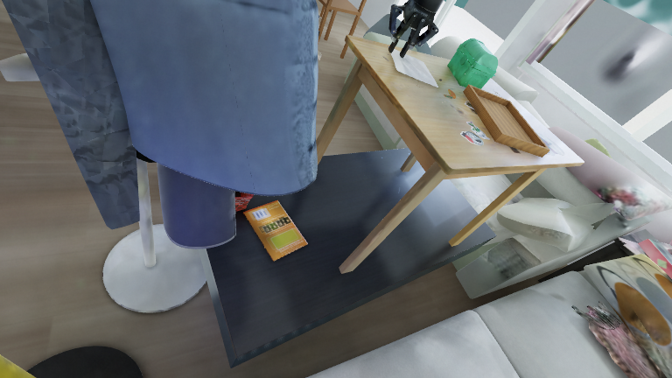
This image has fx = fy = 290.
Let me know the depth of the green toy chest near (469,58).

Approx. 86.4 centimetres.

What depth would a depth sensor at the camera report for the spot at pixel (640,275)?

Approx. 125.1 centimetres.

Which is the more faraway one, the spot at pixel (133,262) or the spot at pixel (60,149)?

The spot at pixel (60,149).

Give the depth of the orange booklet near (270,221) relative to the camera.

Approx. 95.3 centimetres.

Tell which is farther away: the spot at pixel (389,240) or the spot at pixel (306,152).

The spot at pixel (389,240).

